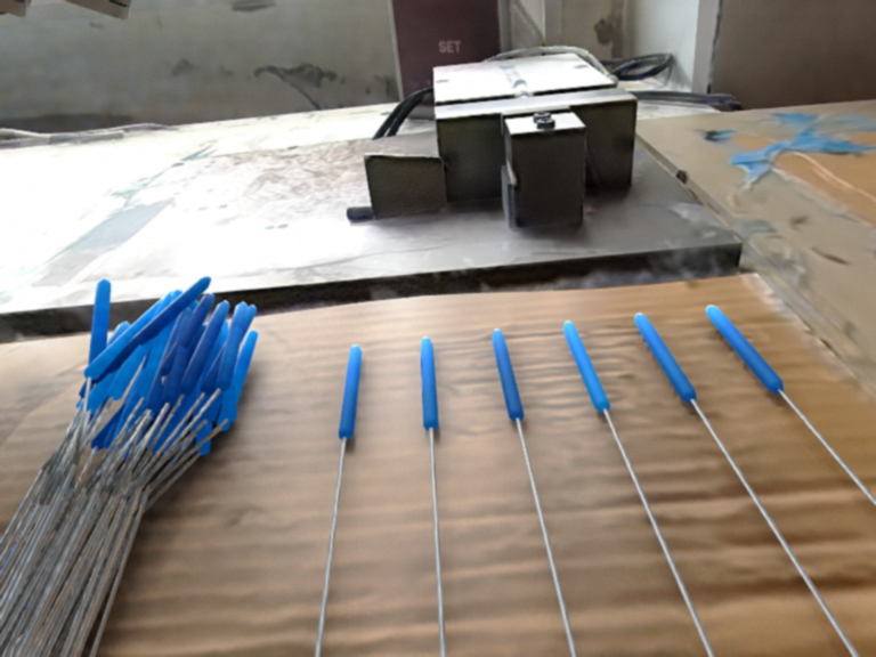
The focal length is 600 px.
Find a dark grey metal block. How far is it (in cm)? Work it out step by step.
Position in the image: (540, 179)
Opposite edges: (543, 111), (543, 224)
Span in the image = 224 − 111 = 113 px
Physical span ≈ 4.8 cm
Depth = focal length × physical span / span in the image = 600 × 4.8 / 113 = 25.5 cm
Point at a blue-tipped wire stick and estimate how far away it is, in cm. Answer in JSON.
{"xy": [346, 418], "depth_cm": 17.1}
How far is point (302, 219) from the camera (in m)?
0.307
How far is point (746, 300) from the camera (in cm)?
21.2
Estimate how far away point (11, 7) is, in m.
0.209
